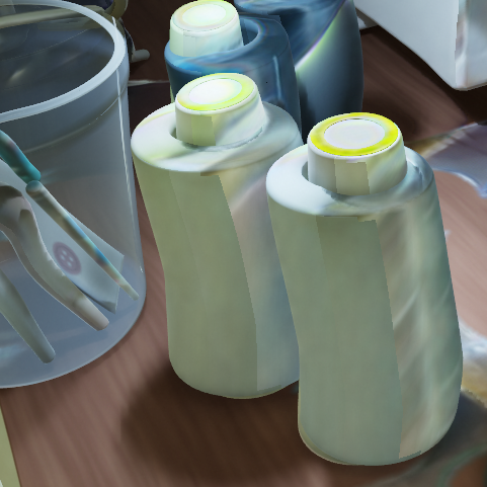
Jaw opening for the pale thread cone @ column 381, row 254?
(a) 2.6 cm
(b) 5.2 cm
(b)
wondering how long the pale thread cone @ column 381, row 254 is
(a) 5.7 cm
(b) 1.4 cm
(c) 11.8 cm
(d) 2.8 cm
(c)
In this picture, how far from the camera is the pale thread cone @ column 381, row 254?
(a) 15.8 cm
(b) 30.5 cm
(b)
